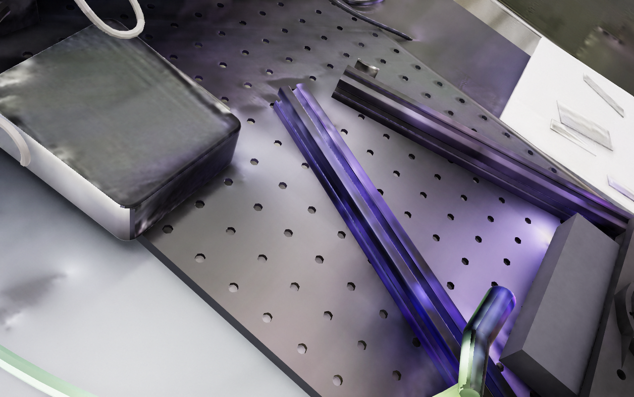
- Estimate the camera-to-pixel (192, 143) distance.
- 27.1 cm
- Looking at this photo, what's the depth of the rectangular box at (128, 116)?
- 26.6 cm
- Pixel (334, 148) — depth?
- 33.1 cm
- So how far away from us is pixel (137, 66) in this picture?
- 28.9 cm
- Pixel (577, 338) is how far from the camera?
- 29.8 cm
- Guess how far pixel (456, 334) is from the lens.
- 28.1 cm
